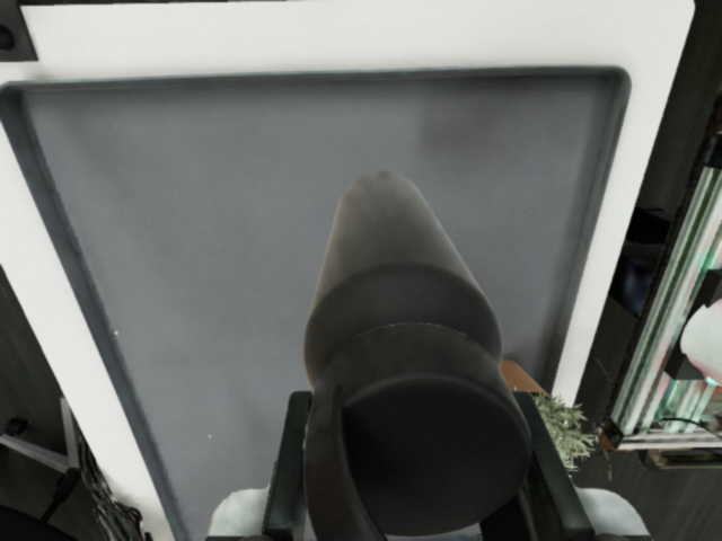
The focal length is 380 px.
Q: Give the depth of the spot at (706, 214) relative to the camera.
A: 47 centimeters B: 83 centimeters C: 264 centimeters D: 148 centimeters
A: A
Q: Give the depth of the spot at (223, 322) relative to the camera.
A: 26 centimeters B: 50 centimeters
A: B
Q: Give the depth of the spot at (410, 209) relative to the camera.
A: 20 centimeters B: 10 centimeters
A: A
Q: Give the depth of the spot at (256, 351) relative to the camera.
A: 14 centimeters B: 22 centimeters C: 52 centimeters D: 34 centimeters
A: C
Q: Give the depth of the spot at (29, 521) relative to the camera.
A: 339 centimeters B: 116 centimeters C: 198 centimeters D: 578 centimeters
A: B
